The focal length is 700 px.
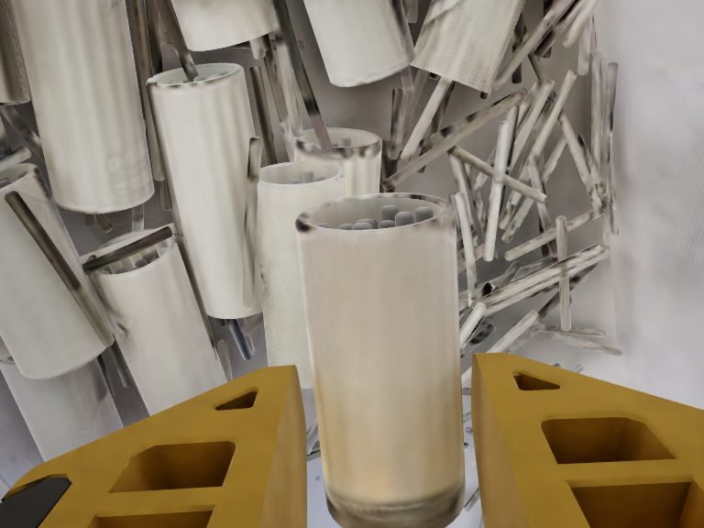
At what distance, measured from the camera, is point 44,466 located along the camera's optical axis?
7.1 cm

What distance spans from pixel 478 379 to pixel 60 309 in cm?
9.0

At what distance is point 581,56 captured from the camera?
0.611 feet

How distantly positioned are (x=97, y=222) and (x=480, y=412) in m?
0.11

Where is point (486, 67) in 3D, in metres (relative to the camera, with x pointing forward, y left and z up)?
(0.158, -0.031, 0.045)

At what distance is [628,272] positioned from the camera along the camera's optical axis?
21.8 cm

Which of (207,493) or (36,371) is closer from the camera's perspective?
(207,493)

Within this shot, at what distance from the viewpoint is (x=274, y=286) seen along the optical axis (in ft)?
0.48

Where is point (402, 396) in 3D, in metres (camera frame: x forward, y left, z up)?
(0.086, -0.006, -0.016)

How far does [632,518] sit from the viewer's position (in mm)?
63

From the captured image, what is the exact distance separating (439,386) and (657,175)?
0.420 ft

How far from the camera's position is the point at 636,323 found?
0.740 feet

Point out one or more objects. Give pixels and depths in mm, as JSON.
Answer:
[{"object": "white cylinder", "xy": [369, 355], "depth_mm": 84}]

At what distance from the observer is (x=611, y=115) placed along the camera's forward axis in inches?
7.39

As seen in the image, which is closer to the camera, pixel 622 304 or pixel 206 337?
pixel 206 337

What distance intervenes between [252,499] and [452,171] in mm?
141

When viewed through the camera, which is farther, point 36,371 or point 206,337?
point 206,337

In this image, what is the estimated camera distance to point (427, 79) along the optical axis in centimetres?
17.7
